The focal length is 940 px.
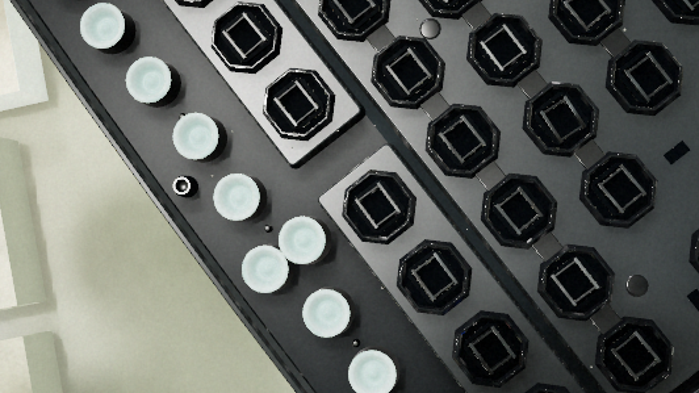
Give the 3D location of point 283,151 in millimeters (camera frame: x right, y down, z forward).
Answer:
(-14, -10, 204)

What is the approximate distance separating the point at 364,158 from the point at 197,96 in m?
0.040

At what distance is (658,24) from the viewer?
195 millimetres

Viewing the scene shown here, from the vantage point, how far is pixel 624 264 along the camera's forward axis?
193 mm

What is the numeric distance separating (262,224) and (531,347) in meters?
0.063

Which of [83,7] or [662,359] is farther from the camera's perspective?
[83,7]

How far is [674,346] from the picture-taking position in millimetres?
191

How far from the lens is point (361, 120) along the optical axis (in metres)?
0.206

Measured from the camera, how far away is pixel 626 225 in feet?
0.631

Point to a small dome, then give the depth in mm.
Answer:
(372, 369), 197 mm

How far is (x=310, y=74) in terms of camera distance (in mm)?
202

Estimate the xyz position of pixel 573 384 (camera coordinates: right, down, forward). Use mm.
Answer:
(46, 39, 194)

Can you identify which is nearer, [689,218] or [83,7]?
[689,218]

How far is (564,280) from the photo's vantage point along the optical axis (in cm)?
19.4

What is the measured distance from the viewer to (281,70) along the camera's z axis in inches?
8.05

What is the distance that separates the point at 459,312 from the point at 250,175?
0.054m
